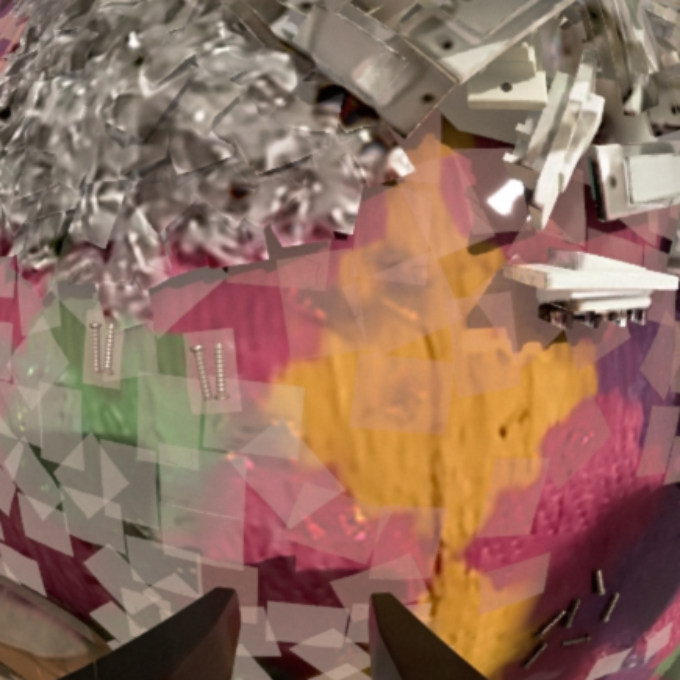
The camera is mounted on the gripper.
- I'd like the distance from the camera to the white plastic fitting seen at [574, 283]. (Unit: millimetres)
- 79 millimeters.
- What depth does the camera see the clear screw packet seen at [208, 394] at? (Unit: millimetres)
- 96 millimeters.
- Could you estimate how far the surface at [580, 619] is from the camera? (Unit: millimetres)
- 107 millimeters.
